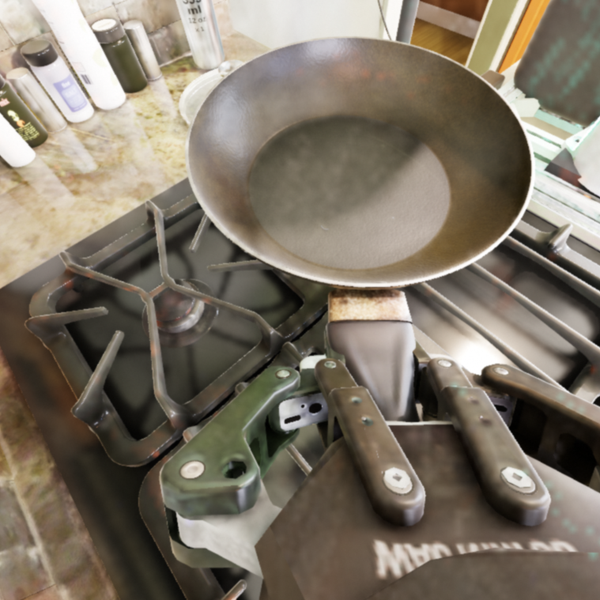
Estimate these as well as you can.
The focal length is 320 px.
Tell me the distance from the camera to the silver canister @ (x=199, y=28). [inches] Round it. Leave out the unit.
21
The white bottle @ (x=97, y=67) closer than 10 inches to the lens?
No.
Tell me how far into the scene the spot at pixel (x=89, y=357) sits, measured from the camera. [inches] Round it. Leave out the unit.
13
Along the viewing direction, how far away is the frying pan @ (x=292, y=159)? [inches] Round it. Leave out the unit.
9
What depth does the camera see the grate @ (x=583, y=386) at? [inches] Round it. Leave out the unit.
11
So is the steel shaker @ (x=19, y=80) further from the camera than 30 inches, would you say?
No.
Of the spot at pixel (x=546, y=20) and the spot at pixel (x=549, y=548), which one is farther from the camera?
spot at pixel (x=546, y=20)
